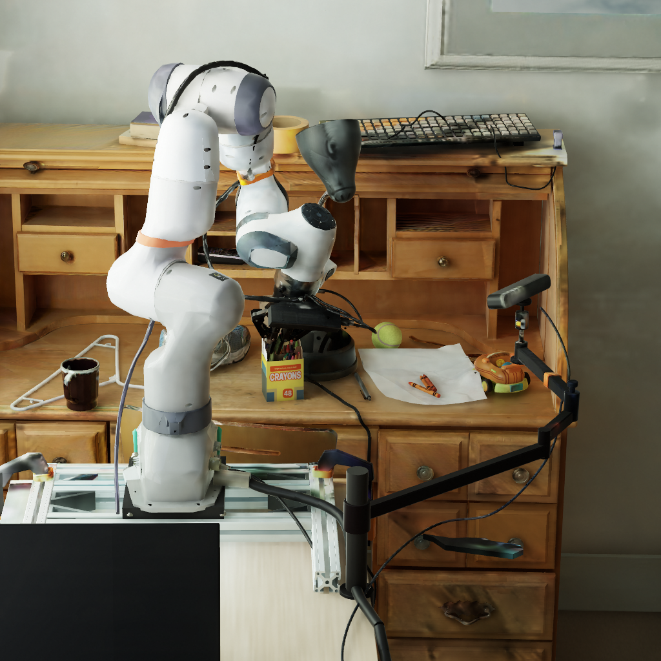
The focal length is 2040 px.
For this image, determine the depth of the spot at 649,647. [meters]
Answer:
The depth is 4.53 metres.
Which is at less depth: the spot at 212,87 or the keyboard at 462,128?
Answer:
The spot at 212,87 is the nearer one.
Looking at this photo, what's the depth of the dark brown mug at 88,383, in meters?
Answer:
3.88 metres or so.
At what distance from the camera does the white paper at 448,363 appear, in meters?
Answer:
Roughly 4.11 metres from the viewpoint.
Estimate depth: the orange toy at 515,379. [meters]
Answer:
The depth is 3.98 metres.
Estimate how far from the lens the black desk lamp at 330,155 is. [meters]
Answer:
It's roughly 3.87 metres from the lens.
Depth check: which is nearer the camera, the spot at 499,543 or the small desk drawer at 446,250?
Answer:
The spot at 499,543 sits closer.
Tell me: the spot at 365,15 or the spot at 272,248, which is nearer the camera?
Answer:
Closer: the spot at 272,248
